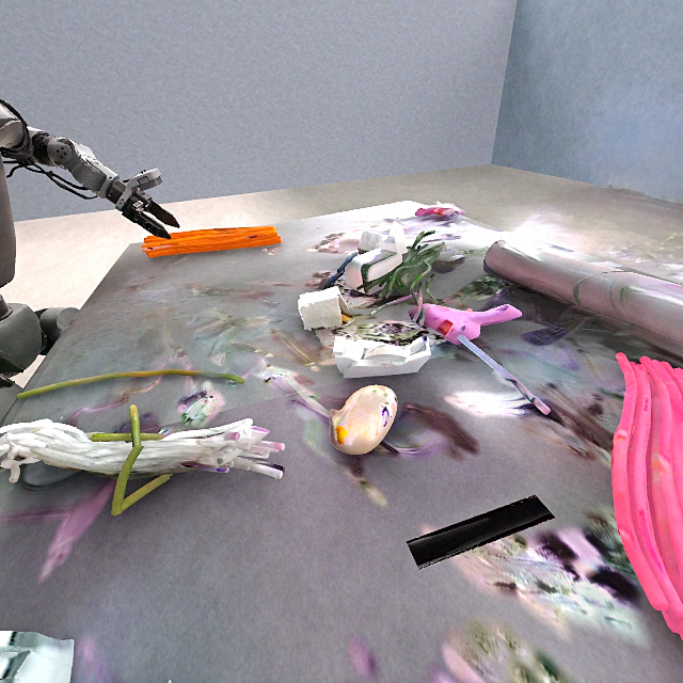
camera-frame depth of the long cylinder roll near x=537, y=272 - 20.5 inches
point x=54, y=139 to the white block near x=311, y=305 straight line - 26.6 inches
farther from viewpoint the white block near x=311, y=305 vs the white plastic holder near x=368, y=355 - The white block
